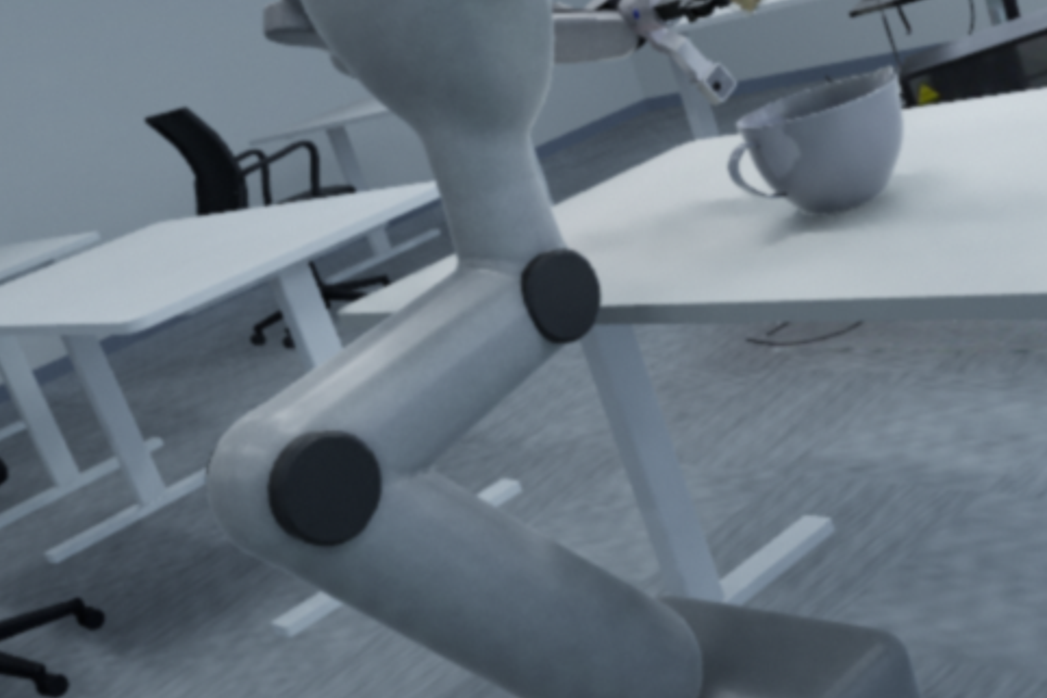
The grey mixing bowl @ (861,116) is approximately 0.7 feet in width.
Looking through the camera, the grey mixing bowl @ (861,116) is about 5.7 feet away.
